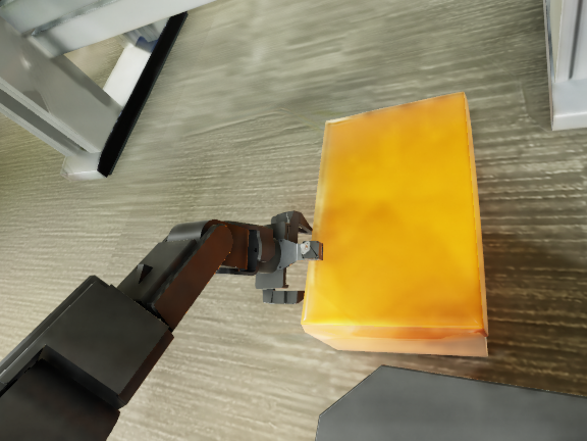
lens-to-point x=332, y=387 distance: 69.5 cm
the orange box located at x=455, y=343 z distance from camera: 54.5 cm
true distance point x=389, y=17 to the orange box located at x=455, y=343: 90.2 cm
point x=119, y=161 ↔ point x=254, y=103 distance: 51.9 cm
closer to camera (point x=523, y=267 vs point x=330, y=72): Point x=523, y=267
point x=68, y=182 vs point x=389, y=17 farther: Point x=68, y=182
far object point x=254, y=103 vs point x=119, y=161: Point x=119, y=161
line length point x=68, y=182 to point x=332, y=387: 121.9 cm
